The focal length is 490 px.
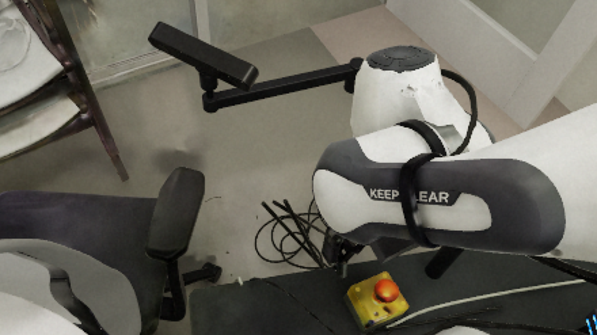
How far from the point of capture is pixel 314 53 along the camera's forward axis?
2.32 m

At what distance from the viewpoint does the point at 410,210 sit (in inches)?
13.70

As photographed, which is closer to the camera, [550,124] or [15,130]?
[550,124]

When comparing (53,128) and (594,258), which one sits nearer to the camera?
(594,258)

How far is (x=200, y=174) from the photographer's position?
3.685 ft

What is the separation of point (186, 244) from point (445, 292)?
52.7 cm

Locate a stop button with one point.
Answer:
(369,309)

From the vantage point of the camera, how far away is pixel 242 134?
78.70 inches

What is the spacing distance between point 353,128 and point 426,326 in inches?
17.69

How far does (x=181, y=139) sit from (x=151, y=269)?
0.92 m

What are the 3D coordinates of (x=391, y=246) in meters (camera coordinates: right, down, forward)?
(0.104, 0.089, 0.545)

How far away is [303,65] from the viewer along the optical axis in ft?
7.43

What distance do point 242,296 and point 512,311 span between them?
0.48 meters

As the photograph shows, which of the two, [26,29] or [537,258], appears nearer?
[537,258]

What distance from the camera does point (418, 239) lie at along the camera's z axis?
35.6cm

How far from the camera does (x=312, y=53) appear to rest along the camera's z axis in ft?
7.61

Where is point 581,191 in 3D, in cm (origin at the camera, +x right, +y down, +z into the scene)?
(15.1, 1.4, 26.6)

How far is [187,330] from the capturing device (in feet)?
4.96

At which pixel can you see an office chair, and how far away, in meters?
(124, 265), 1.127 meters
